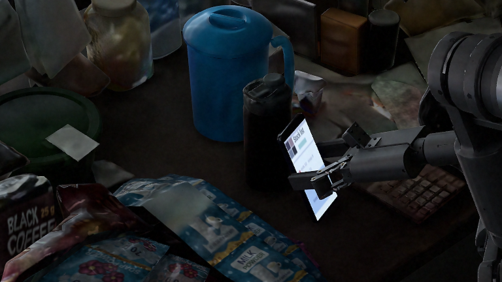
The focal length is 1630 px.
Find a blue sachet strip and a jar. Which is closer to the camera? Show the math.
Blue sachet strip: at (165, 198), depth ≈ 237.1 cm
Jar: at (115, 40), depth ≈ 264.8 cm
Depths: 237.1 < 264.8
Closer to the camera: blue sachet strip
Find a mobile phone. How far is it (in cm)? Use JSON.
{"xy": [291, 136], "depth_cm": 239.0}
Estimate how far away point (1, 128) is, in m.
2.510
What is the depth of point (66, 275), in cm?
223.8
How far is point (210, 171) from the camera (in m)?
2.550
